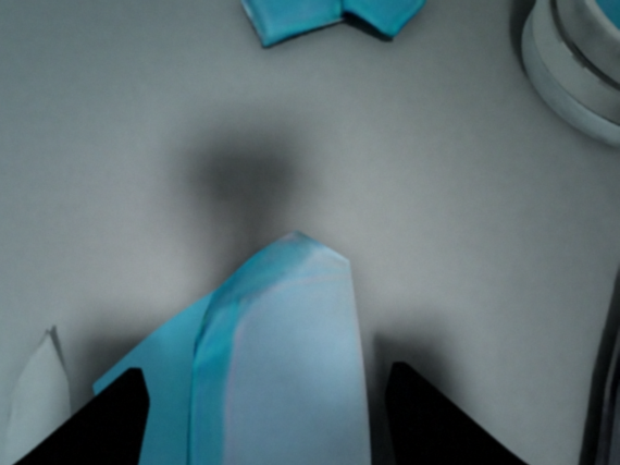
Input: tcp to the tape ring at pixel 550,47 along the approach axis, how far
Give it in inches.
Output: About 2.7 inches.
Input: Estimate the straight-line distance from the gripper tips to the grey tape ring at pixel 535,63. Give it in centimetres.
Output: About 13.5 centimetres.
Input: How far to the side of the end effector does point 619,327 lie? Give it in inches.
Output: Right: 3.7 inches.
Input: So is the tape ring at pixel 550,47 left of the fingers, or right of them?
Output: Right.
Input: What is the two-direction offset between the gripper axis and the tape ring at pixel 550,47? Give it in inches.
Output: Right: 3.5 inches and up: 2.9 inches.
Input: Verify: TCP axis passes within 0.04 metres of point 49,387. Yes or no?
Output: No.
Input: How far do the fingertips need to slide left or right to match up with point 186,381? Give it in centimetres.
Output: Left: 2.3 centimetres.
